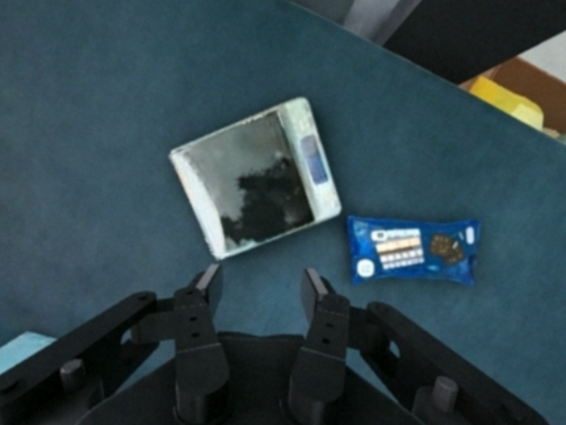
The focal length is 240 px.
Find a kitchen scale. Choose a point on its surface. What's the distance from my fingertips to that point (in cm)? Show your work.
Where the fingertips would meet: pixel (262, 283), depth ~ 15.1 cm
Kitchen scale: pixel (258, 194), depth ~ 20.4 cm
Forward = object depth - fingertip depth = 20.4 - 15.1 = 5.3 cm
Right of the fingertips ~ -0.4 cm
Down from the fingertips ~ -6.6 cm
Total distance = sqrt(forward**2 + right**2 + down**2) = sqrt(5.3**2 + (-0.4)**2 + (-6.6)**2) = 8.5 cm
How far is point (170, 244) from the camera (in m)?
0.233
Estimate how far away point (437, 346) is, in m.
0.079
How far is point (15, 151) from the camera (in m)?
0.215
